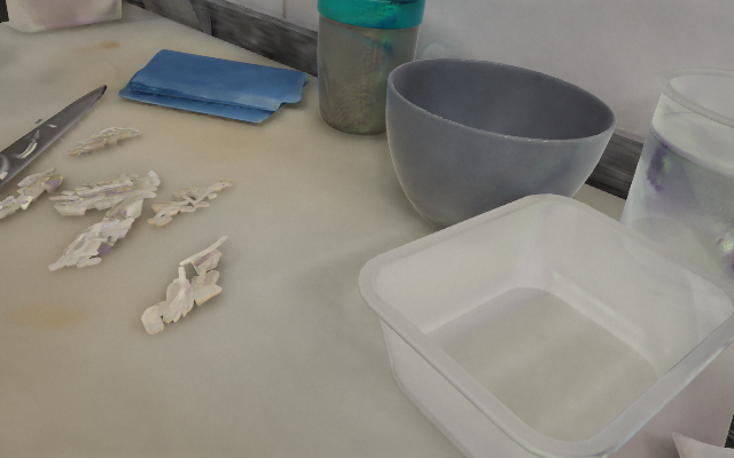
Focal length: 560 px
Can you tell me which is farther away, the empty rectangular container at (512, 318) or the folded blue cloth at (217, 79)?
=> folded blue cloth
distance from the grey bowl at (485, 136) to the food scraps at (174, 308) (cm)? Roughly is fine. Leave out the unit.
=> 18
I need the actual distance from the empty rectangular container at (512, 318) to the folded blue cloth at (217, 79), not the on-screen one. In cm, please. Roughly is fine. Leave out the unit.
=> 36
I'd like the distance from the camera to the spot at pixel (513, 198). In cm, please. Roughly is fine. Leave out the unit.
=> 32
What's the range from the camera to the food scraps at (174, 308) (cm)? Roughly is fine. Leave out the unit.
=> 28
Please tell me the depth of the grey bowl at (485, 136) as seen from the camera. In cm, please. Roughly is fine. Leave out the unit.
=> 30
